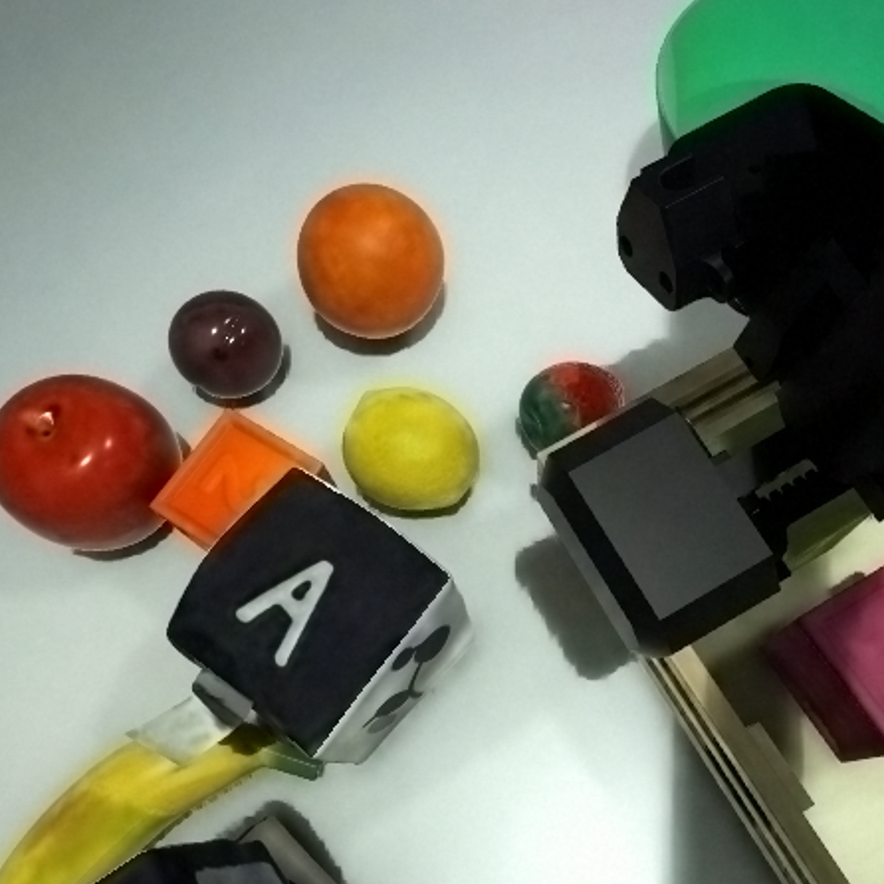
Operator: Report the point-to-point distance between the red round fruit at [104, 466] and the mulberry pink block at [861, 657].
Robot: 12 inches
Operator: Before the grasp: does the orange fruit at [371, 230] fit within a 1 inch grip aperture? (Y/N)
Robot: N
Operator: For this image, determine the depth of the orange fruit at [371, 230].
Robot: 13 inches
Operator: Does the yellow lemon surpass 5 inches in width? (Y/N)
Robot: N
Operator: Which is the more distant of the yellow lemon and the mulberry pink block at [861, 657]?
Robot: the yellow lemon
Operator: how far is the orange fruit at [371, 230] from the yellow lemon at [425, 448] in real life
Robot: 4 inches
